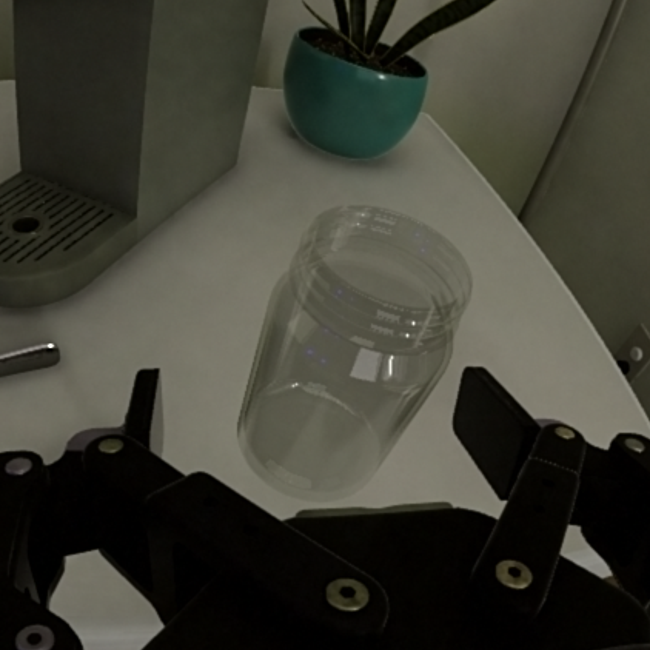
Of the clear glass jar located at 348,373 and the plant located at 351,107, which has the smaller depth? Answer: The clear glass jar
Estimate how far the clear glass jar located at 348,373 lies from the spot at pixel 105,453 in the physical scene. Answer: 11.9 centimetres
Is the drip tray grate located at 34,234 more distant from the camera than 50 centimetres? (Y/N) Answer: N
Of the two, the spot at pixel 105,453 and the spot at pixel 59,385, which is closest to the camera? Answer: The spot at pixel 105,453
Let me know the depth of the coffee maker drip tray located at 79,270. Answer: 31.7 centimetres
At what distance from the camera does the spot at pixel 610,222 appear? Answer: 93.4 centimetres
